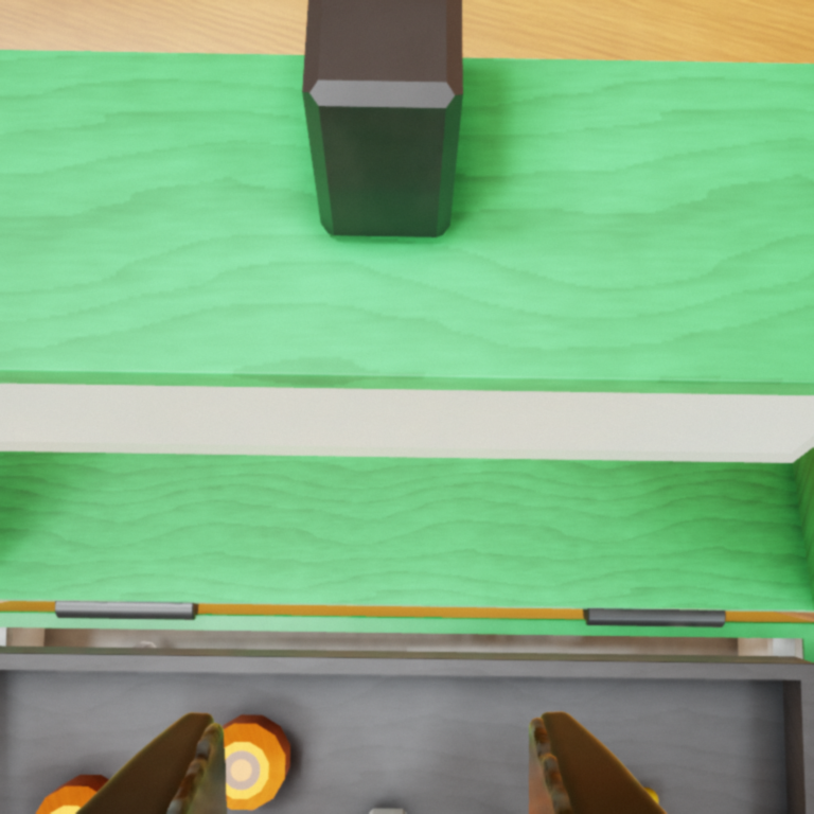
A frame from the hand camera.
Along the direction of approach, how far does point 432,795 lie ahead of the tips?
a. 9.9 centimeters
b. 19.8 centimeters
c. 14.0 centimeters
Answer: a.
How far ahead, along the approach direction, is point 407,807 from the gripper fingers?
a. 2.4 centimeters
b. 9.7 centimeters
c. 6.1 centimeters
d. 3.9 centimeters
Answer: b.
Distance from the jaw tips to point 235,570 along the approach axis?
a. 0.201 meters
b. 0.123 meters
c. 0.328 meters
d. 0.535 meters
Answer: b.
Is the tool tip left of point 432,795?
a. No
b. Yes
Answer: b.
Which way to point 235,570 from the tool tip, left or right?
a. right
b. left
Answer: b.
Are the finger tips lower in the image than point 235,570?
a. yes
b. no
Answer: a.
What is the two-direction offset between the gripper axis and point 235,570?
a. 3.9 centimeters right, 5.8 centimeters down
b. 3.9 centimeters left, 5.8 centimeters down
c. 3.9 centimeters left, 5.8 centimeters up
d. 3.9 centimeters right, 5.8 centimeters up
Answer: b.
